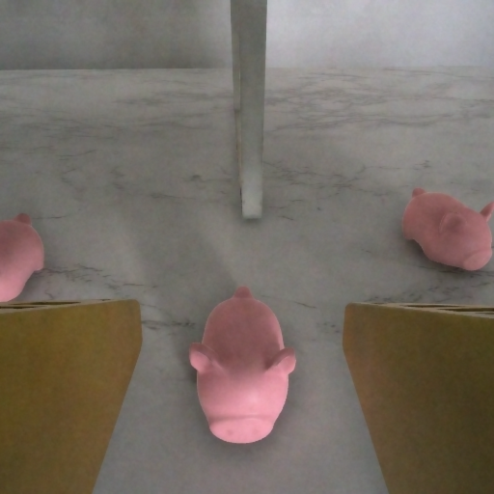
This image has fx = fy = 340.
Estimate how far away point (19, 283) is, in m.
0.153
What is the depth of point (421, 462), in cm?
5.5
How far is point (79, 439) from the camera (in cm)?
6.1
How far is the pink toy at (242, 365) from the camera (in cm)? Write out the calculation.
Actual size ≈ 4.4 cm
Edge pixels: (219, 304), (269, 434)
Apparent size = √((269 - 219)² + (434 - 304)²) = 139 px
Distance = focal length · actual size / apparent size = 340 · 4.4 / 139 = 10.8 cm
